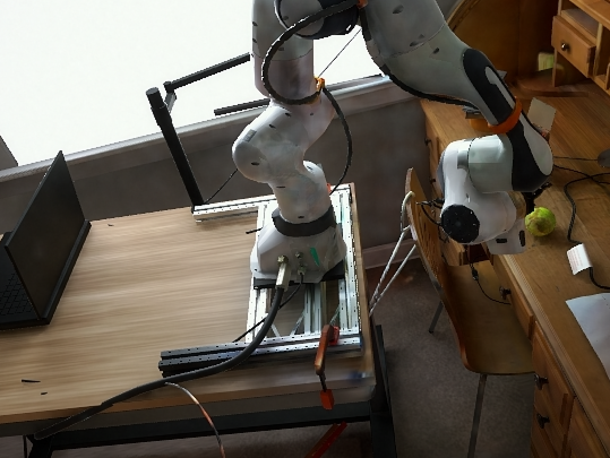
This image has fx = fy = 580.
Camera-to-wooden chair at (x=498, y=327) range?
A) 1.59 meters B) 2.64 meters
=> A
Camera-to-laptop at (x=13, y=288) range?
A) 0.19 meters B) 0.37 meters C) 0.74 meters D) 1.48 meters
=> D
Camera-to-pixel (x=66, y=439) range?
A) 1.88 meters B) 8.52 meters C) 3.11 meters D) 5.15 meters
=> A
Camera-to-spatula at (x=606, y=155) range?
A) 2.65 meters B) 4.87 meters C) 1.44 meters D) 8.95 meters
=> C
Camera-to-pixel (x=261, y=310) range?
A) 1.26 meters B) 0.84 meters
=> A
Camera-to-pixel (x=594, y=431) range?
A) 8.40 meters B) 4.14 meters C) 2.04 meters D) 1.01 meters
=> D
